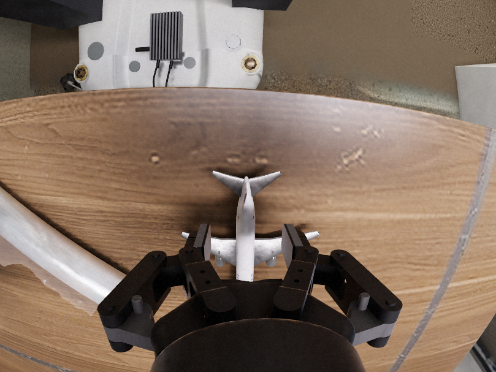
What offset, measured in the gripper's frame, separates the fingertips from pixel (103, 178)? Report lengths in centimeters. Reply in plain English.
Answer: I can touch pixel (103, 178) with my fingertips by moving 13.3 centimeters left, 3.0 centimeters up and 5.6 centimeters forward.
Give the up/down error between the gripper's forward axis and pixel (447, 155), measured in the wrist camera view. Report lengths in centimeters. Reply in plain English.
Answer: To bring the jaws onto pixel (447, 155) vertically in the wrist view, the gripper should travel 5.6 centimeters up.
Next target pixel (382, 355): what gripper-frame move gets the fingertips there? Report lengths in centimeters. Reply in plain English.
Answer: Getting the fingertips onto pixel (382, 355) requires moving 22.1 centimeters right, 26.0 centimeters down and 7.2 centimeters forward.
